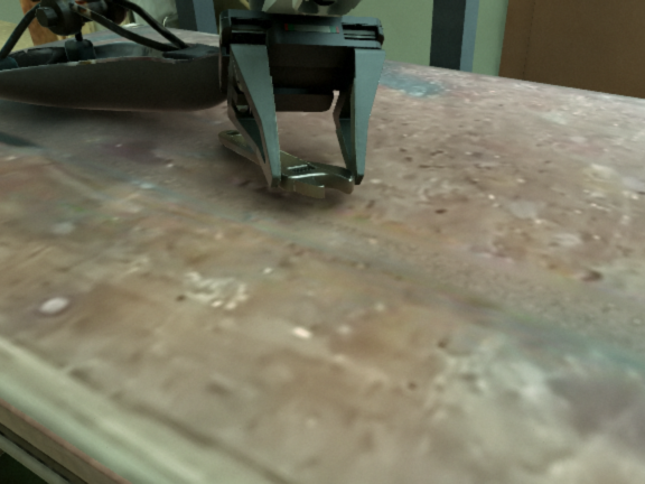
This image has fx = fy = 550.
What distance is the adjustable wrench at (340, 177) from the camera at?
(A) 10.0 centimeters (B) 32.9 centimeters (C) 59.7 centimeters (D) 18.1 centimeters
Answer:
B
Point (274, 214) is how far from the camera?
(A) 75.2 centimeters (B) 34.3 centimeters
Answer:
B
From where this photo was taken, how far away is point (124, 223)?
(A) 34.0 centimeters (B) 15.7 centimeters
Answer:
A
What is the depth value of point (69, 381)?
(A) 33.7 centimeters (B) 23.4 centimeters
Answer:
B
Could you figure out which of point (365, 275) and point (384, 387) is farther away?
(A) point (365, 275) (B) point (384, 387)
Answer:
A
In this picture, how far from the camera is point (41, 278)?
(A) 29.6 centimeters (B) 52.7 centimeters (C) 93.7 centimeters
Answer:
A
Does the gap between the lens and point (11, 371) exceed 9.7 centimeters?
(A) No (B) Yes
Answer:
B
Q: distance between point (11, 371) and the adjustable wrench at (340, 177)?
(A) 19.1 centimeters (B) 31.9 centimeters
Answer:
A
